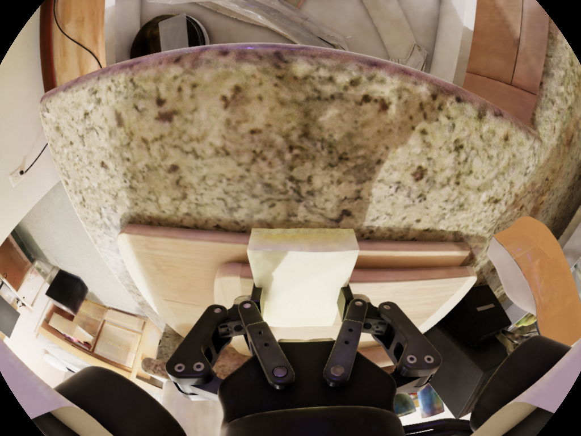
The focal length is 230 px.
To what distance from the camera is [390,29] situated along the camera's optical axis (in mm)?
182

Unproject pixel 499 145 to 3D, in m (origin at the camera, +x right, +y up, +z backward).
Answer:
(0.204, 0.071, -0.146)

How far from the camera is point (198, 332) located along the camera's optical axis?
0.108m

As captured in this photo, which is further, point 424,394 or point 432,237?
point 424,394

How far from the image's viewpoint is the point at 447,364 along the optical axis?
259 millimetres

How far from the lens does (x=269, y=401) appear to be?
0.073m

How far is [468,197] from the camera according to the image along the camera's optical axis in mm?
187

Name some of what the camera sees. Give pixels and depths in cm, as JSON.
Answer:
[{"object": "paper napkin", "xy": [401, 46], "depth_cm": 19.5}, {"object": "sponge", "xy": [295, 285], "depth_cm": 15.6}, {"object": "orange bag", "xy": [535, 267], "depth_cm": 14.3}]

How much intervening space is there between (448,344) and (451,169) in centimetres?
30.1

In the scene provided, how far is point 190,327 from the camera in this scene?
1.127ft

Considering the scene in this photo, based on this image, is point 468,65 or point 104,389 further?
point 468,65

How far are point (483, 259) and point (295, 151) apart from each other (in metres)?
0.328

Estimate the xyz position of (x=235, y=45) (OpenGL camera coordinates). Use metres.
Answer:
(-0.037, 0.115, -0.118)

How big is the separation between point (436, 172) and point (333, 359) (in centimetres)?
17.3

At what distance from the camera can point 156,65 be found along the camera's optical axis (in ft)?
0.379

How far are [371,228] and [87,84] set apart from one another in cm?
29.9

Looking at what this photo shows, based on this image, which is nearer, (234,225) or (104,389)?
(104,389)

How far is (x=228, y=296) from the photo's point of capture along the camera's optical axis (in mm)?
229
